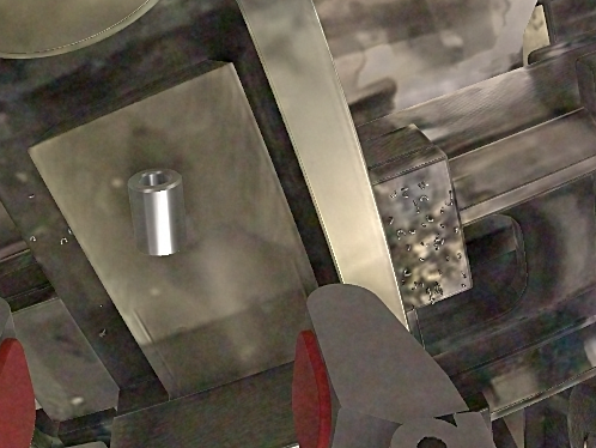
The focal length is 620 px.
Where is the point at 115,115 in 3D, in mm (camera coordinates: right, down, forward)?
(-50, -30, 165)

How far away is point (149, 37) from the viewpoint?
171 millimetres

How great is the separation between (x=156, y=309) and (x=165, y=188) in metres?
0.053

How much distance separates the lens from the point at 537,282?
29.4cm

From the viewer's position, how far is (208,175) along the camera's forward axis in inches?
7.02

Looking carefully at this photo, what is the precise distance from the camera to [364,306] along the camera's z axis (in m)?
0.152

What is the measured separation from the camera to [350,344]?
139 millimetres

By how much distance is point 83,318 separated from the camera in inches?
8.39

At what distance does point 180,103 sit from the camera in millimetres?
167

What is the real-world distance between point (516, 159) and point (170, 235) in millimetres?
141

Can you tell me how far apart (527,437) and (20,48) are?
1.740 feet

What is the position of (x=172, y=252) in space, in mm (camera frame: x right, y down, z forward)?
(-35, 8, 171)

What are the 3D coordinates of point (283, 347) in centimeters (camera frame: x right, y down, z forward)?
(-0.5, 4.3, 21.4)

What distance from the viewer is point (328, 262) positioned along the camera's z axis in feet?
0.715

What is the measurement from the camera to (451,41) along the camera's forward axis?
317mm
